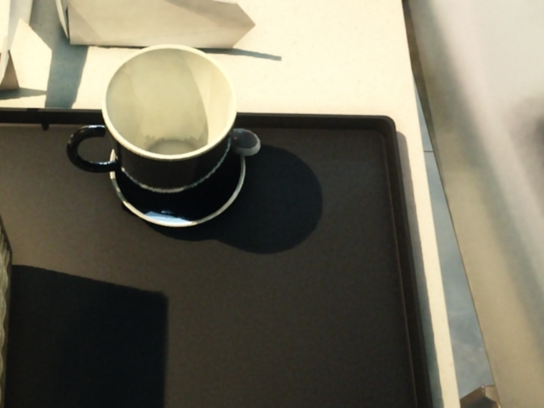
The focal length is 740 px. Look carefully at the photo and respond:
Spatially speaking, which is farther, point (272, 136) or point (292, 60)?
point (292, 60)

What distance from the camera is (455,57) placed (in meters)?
0.601

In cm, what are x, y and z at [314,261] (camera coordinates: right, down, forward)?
(3.1, 4.3, 54.8)

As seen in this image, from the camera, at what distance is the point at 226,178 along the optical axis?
0.558m

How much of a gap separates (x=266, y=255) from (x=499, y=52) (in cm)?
22.2

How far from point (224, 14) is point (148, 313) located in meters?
0.243

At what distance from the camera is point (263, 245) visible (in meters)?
0.549

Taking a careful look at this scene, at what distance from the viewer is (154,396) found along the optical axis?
493mm

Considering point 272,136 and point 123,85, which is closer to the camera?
point 123,85

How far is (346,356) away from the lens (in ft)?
1.706

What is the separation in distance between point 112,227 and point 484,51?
30.4cm

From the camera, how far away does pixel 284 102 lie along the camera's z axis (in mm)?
612

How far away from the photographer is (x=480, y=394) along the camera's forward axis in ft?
1.940

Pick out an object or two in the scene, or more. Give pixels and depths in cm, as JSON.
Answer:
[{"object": "mug", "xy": [185, 146], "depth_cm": 56.6}]

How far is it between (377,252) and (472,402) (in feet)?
0.531

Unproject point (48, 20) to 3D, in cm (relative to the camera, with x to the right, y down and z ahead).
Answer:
(-18.9, -15.5, 62.3)

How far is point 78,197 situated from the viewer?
0.549 m
